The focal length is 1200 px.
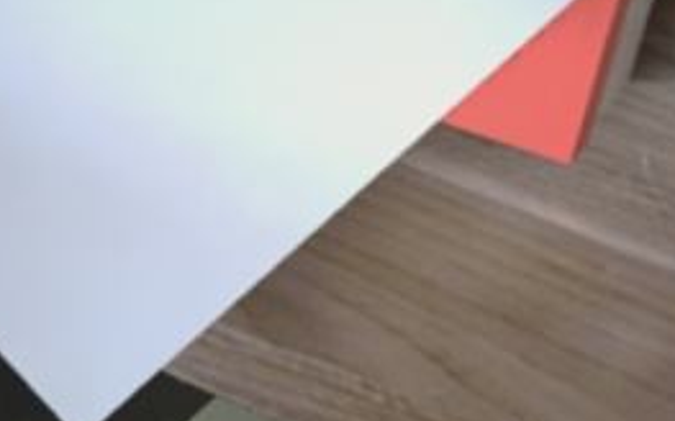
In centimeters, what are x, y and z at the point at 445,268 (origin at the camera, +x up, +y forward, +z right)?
(-1.8, 38.2, 3.5)

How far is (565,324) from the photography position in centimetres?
37.1

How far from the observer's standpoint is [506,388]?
1.267ft

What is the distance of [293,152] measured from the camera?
0.967 ft

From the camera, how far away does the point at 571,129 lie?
0.267m

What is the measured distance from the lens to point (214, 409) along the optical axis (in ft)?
5.064

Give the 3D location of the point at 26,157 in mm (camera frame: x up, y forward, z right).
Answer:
(14, 327, -81)

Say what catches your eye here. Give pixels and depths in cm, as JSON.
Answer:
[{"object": "red lid", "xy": [519, 101], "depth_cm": 27.0}]

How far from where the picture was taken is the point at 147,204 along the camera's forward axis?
0.316 meters

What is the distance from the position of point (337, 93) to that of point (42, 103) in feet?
0.272

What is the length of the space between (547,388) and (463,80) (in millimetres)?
144

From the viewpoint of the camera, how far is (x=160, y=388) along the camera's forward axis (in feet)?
3.150

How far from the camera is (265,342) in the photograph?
1.370ft
